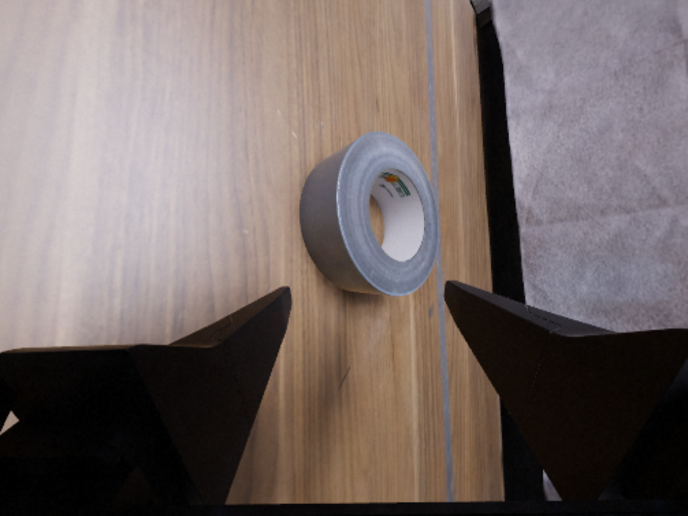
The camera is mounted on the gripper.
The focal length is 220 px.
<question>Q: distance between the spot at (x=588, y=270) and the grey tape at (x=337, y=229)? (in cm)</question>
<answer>46.2 cm</answer>
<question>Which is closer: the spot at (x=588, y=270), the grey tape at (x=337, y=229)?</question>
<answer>The grey tape at (x=337, y=229)</answer>
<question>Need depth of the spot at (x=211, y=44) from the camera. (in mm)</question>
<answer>143 mm</answer>
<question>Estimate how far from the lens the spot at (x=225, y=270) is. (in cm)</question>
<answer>14.3 cm</answer>
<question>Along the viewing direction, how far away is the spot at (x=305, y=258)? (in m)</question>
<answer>0.183 m</answer>
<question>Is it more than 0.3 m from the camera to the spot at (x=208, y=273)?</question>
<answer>No</answer>
